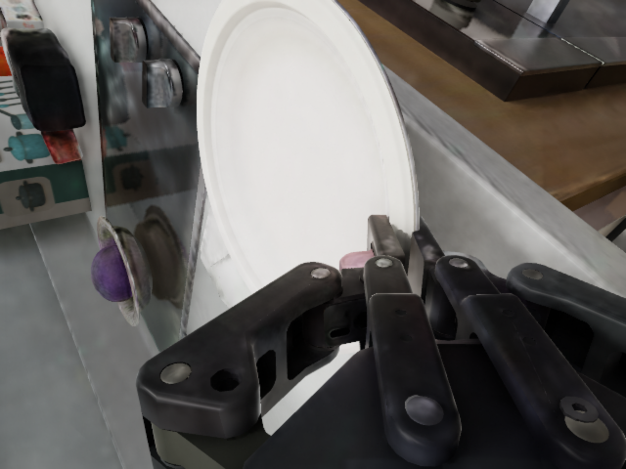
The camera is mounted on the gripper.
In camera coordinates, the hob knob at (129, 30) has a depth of 40.3 centimetres.
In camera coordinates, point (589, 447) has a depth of 6.6 centimetres.
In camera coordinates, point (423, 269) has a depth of 13.4 centimetres.
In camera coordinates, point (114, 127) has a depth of 57.4 centimetres.
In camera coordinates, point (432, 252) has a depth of 13.6 centimetres.
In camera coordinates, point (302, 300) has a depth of 10.9 centimetres.
